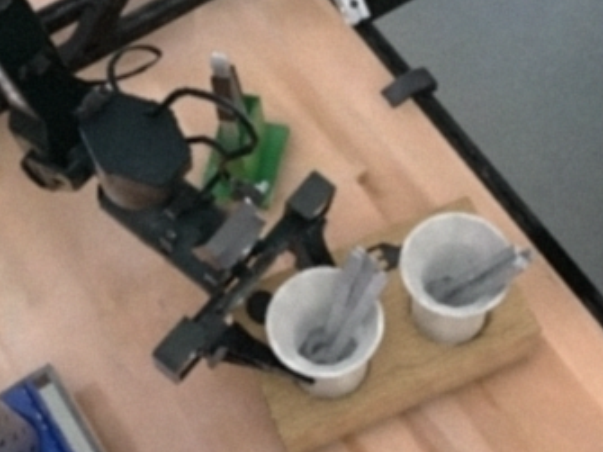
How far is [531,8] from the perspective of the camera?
197.7 centimetres

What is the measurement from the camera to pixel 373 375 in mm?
728

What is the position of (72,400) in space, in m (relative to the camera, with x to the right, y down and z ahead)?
(-0.177, 0.135, 0.755)

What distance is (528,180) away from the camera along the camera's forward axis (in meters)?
1.803

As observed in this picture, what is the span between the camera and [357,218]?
86.0cm

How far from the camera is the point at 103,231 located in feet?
2.858

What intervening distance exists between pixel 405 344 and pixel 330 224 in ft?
0.534

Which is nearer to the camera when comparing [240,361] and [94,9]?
[240,361]

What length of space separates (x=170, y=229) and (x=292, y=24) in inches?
14.00

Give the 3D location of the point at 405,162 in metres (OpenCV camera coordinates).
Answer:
(0.096, -0.058, 0.881)

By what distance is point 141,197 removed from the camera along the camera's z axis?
2.135 ft

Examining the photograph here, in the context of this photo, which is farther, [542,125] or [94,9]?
[542,125]

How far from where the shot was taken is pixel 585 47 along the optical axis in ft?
6.317

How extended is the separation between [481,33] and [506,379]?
1.296 m

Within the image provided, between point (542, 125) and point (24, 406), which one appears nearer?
point (24, 406)

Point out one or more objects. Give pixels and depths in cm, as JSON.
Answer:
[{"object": "fork", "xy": [490, 263], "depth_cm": 66.7}]

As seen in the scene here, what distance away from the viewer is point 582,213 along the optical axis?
69.52 inches

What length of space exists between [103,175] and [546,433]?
0.403 meters
